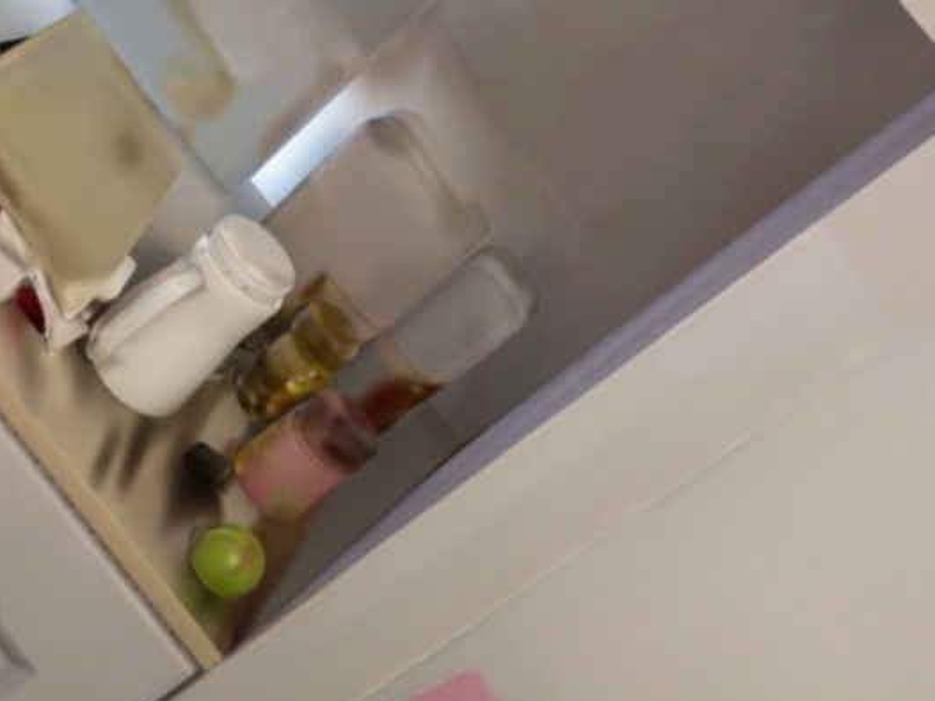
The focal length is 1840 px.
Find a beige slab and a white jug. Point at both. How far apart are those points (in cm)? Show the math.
Beige slab: at (63, 116), depth: about 117.9 cm
White jug: at (151, 365), depth: about 114.2 cm
Difference in the image plane: about 17.1 cm
Depth difference = 117.9 - 114.2 = 3.7 cm
Straight-line distance = sqrt(difference in the image plane^2 + depth difference^2) = sqrt(17.1^2 + 3.7^2) = 17.5 cm
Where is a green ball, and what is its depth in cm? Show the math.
Pixel: (231, 555)
Edge pixels: (201, 532), (255, 586)
Span in the image = sqrt((255 - 201)^2 + (586 - 532)^2) = 76 px
True span: about 4.6 cm
Distance from the camera = focal length * true span / span in the image = 1840 * 4.6 / 76 = 111.4 cm
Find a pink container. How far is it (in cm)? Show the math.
Pixel: (288, 465)
Edge pixels: (263, 431), (314, 501)
Span in the image = sqrt((314 - 263)^2 + (501 - 431)^2) = 87 px
True span: about 5.6 cm
Distance from the camera = focal length * true span / span in the image = 1840 * 5.6 / 87 = 118.4 cm
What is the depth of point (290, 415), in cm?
118.5
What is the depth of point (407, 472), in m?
1.361
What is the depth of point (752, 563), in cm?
93.0
